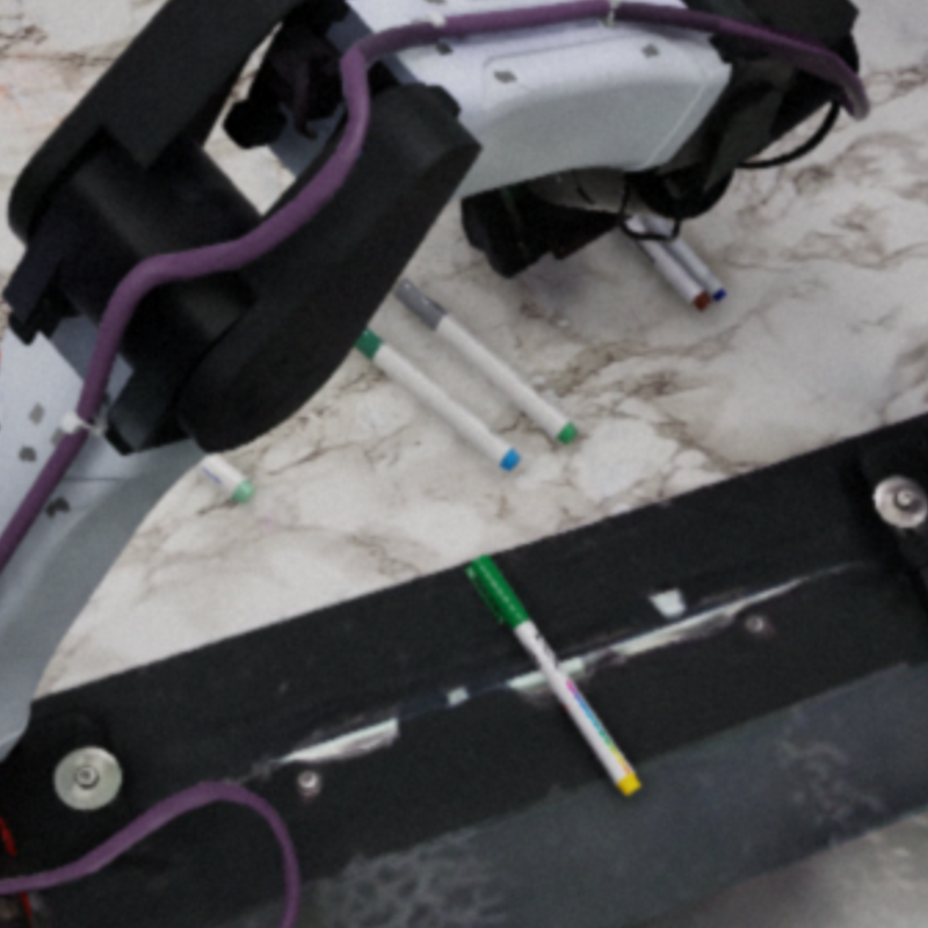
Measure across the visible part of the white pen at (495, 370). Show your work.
Real size ≈ 9.4 cm
Edge pixels: (439, 321), (572, 438)
Apparent size = √((572 − 439)² + (438 − 321)²) = 177 px
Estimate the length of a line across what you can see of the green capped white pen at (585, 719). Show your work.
Real size ≈ 10.2 cm
Edge pixels: (522, 623), (634, 792)
Apparent size = √((634 − 522)² + (792 − 623)²) = 203 px
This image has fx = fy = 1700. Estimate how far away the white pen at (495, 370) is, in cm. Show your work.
Distance = focal length × real size ÷ apparent size = 1700 × 9.4 ÷ 177 = 90.3 cm
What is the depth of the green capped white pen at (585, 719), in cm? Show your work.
Distance = focal length × real size ÷ apparent size = 1700 × 10.2 ÷ 203 = 85.4 cm
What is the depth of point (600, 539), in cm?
88.0
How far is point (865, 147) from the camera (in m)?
0.985
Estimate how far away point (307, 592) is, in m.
0.845
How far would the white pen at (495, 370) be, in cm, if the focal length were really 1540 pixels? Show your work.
Distance = focal length × real size ÷ apparent size = 1540 × 9.4 ÷ 177 = 81.8 cm
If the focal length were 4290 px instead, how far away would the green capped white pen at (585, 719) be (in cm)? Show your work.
Distance = focal length × real size ÷ apparent size = 4290 × 10.2 ÷ 203 = 215.6 cm
